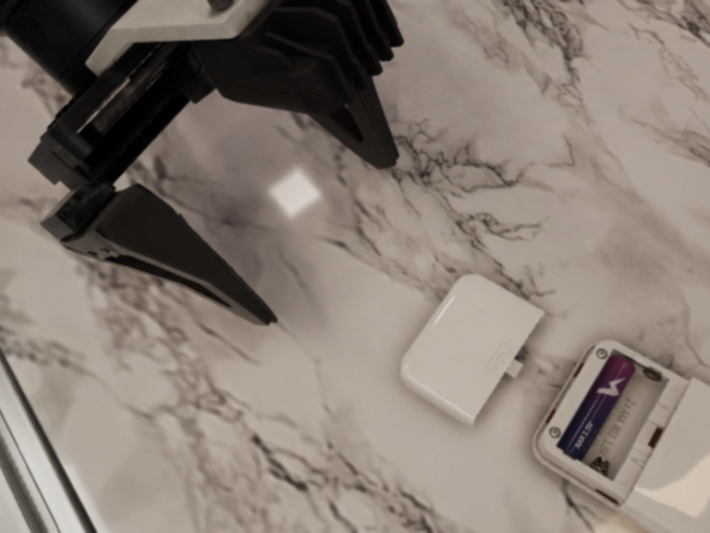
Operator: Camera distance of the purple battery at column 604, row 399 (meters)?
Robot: 0.279
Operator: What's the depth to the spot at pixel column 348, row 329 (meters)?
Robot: 0.317
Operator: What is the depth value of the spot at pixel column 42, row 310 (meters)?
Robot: 0.333
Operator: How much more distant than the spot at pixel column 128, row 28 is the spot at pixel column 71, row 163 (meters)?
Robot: 0.032
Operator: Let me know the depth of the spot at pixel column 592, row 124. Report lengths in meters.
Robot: 0.352
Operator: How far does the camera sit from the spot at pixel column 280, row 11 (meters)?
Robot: 0.178
